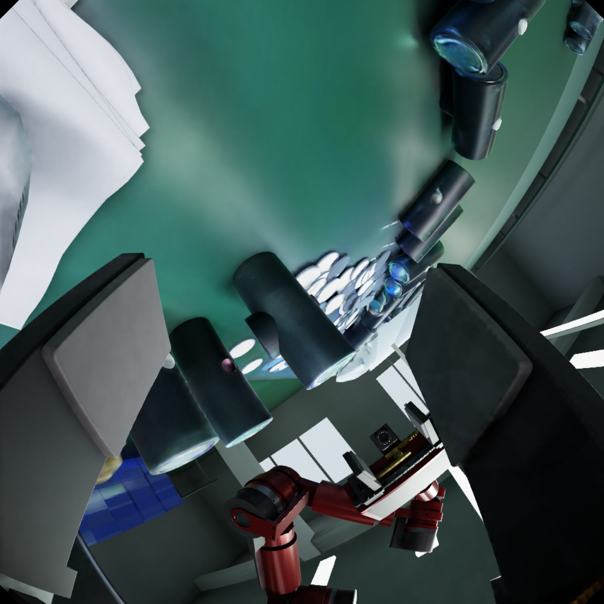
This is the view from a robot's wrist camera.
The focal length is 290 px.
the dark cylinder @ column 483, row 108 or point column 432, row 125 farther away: point column 432, row 125
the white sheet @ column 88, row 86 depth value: 6.1cm
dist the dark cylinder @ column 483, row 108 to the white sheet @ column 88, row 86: 26.0cm
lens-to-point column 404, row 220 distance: 34.3cm
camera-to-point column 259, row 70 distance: 10.6cm
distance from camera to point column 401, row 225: 38.4cm
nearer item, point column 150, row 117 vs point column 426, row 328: point column 426, row 328
